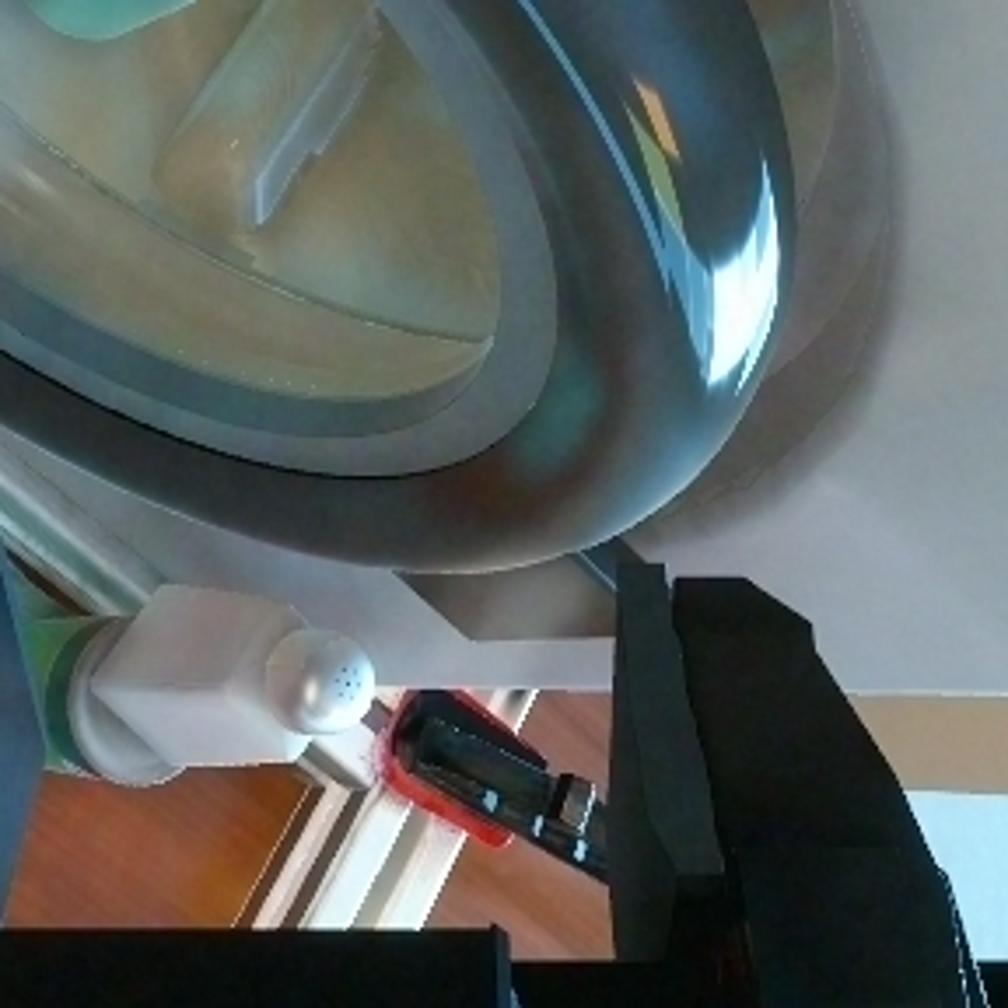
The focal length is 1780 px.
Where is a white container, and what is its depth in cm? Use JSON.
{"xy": [197, 687], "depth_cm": 42.5}
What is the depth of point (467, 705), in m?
0.559
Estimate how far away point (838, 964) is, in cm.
10.8
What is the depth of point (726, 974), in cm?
11.3
